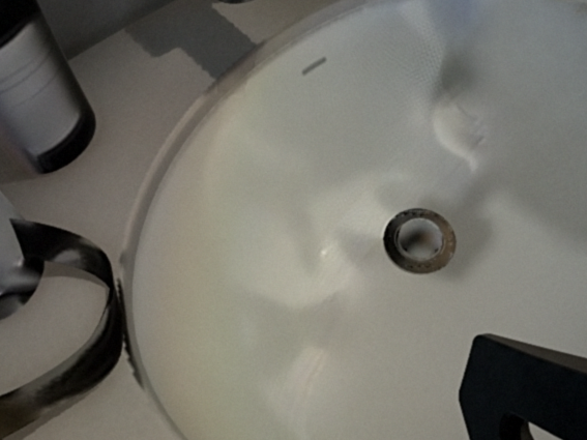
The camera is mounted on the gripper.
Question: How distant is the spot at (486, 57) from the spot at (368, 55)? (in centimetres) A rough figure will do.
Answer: 11 centimetres

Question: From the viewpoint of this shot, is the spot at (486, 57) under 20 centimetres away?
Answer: No

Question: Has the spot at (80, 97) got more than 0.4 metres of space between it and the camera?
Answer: No

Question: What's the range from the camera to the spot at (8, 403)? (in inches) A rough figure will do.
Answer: 7 inches

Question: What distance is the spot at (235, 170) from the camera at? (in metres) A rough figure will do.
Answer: 0.33 metres

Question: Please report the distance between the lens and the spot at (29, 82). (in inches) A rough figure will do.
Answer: 8 inches

